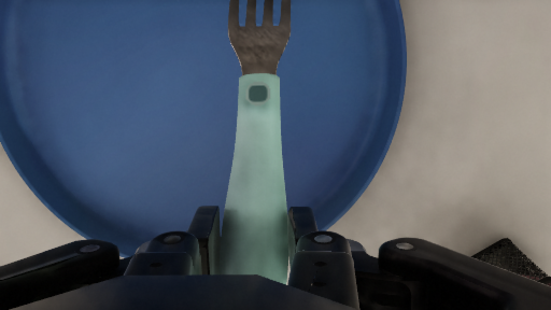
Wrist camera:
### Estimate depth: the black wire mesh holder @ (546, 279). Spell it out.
thirty-one centimetres

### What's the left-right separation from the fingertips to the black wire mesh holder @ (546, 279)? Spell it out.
right by sixteen centimetres

